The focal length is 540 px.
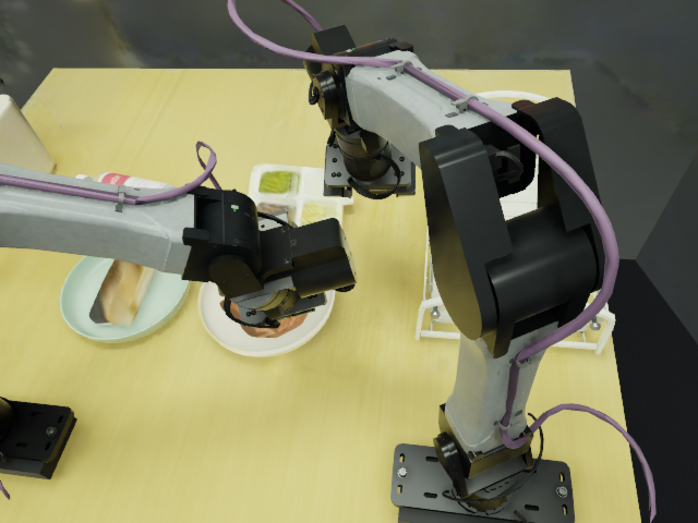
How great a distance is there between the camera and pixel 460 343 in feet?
1.404

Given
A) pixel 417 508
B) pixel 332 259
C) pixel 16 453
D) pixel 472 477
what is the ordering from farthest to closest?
pixel 16 453 > pixel 417 508 > pixel 472 477 > pixel 332 259

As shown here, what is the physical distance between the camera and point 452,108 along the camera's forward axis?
0.344m

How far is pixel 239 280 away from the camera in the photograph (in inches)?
18.97

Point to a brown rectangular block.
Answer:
(131, 286)

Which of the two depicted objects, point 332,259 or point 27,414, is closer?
point 332,259

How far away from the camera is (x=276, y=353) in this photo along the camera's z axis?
759 mm

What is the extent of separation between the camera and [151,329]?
2.647ft

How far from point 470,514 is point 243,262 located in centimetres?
38.1

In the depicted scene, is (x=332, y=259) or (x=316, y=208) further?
(x=316, y=208)

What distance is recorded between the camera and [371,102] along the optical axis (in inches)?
17.03

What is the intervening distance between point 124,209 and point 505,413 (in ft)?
1.144

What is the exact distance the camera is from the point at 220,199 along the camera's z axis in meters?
0.481

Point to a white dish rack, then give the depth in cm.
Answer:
(436, 306), 72.5 cm

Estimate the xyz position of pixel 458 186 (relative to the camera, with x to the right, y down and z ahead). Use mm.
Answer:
(60, -41, 295)

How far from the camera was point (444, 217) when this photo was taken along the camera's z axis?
310 mm

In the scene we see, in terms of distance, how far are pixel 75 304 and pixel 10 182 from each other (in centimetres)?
51.6

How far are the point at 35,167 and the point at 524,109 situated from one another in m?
0.983

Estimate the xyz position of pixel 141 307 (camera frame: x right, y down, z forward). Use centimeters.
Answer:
(-32.7, 7.3, 85.2)
